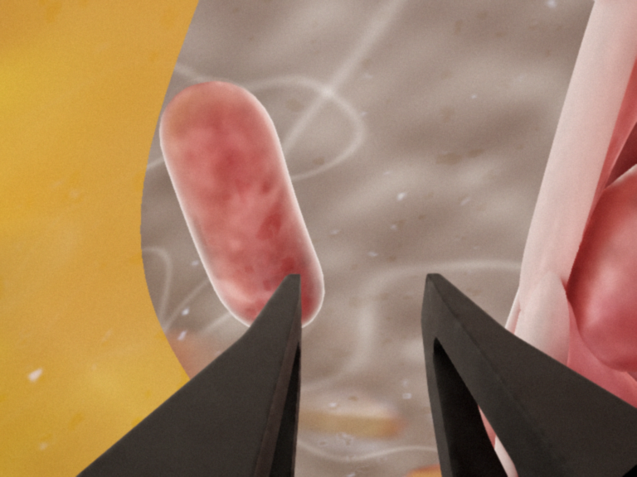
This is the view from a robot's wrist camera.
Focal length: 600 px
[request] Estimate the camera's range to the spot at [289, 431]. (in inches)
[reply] around 5 inches
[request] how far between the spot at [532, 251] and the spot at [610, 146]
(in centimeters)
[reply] around 4 centimeters
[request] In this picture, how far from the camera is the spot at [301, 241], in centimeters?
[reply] around 18 centimeters
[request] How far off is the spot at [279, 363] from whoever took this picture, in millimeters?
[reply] around 89 millimeters
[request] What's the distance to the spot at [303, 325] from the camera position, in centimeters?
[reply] around 19 centimeters
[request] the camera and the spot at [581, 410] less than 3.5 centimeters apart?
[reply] no
